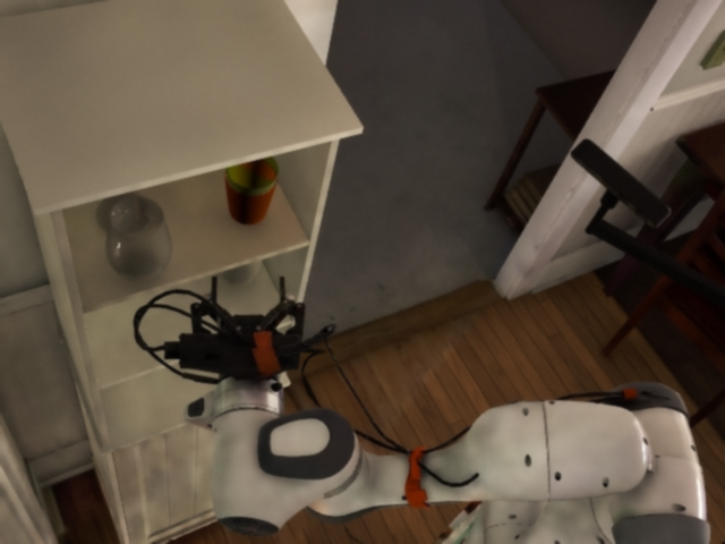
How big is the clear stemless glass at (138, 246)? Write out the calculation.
Actual size ≈ 11.7 cm
Endpoints: (138, 196), (138, 280)
Size in the image = 280 - 196 = 84 px
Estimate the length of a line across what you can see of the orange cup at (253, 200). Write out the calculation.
Actual size ≈ 6.3 cm
Endpoints: (227, 198), (270, 202)
Size in the image = √((270 - 227)² + (202 - 198)²) = 43 px
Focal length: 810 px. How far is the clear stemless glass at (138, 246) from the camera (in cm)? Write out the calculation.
Distance = focal length × actual size / size in the image = 810 × 11.7 / 84 = 112.8 cm
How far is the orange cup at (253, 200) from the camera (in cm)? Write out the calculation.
Distance = focal length × actual size / size in the image = 810 × 6.3 / 43 = 118.7 cm
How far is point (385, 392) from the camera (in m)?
2.638
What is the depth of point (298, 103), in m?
1.038
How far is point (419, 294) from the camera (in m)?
2.879
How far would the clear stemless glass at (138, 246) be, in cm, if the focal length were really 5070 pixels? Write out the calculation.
Distance = focal length × actual size / size in the image = 5070 × 11.7 / 84 = 706.2 cm
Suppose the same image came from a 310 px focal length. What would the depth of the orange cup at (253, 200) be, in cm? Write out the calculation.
Distance = focal length × actual size / size in the image = 310 × 6.3 / 43 = 45.4 cm
